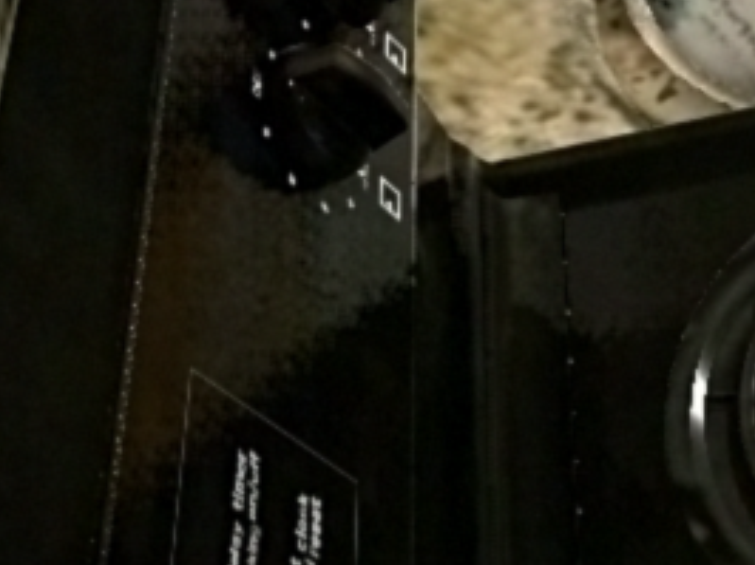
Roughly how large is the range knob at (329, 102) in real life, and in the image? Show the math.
Real size: about 4.9 cm
Edge pixels: (283, 48), (373, 152)
Apparent size = sqrt((373 - 283)^2 + (152 - 48)^2) = 138 px
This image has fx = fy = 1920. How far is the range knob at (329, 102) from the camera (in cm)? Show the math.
Depth = focal length * real size / apparent size = 1920 * 4.9 / 138 = 68.2 cm
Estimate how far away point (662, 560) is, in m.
0.76
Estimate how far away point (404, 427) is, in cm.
63.8
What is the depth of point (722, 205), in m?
0.86
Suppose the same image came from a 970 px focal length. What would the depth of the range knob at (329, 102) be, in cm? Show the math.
Depth = focal length * real size / apparent size = 970 * 4.9 / 138 = 34.4 cm
